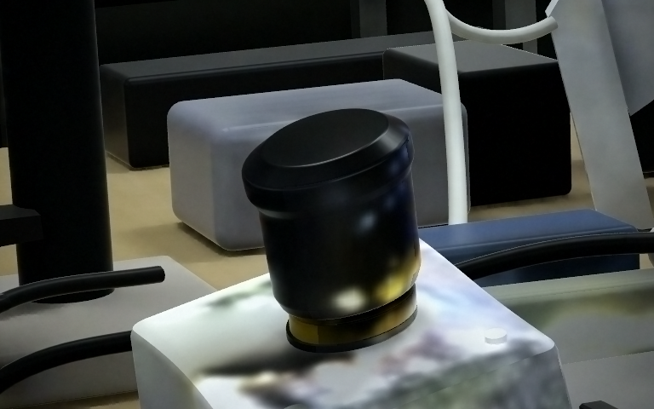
The distance of the black cord at pixel (107, 280) from the point at (78, 269) is about 16 centimetres.
Of the black cord at pixel (107, 280) and the point at (594, 139), the lower depth value goes to the black cord at pixel (107, 280).
The camera depth at the point at (386, 362) is 55 centimetres.
The distance separating the point at (610, 160) and the point at (386, 362) is roughly 53 centimetres.
From the lens, the point at (429, 112) is about 109 centimetres away.
Of the point at (78, 269) and the point at (610, 160), the more remote from the camera is the point at (610, 160).
From where the picture was taken, the point at (421, 245) is about 60 centimetres away.
